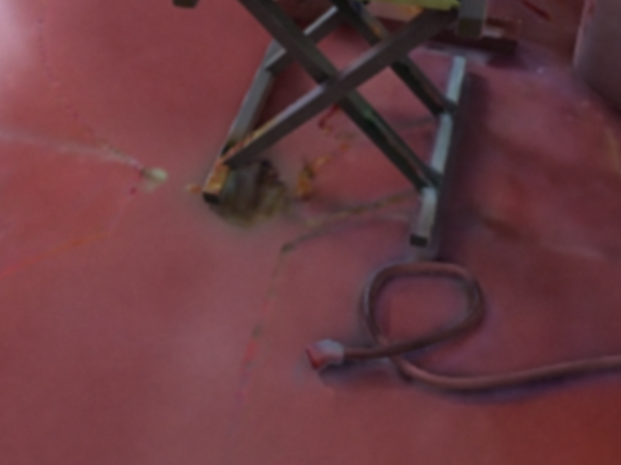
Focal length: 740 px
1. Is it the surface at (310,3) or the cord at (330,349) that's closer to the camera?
the cord at (330,349)
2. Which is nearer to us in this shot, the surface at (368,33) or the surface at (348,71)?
the surface at (348,71)
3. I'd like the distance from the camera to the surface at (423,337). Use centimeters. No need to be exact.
70 cm
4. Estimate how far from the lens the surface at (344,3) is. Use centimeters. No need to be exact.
77 cm
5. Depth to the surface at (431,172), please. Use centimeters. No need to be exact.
81 cm
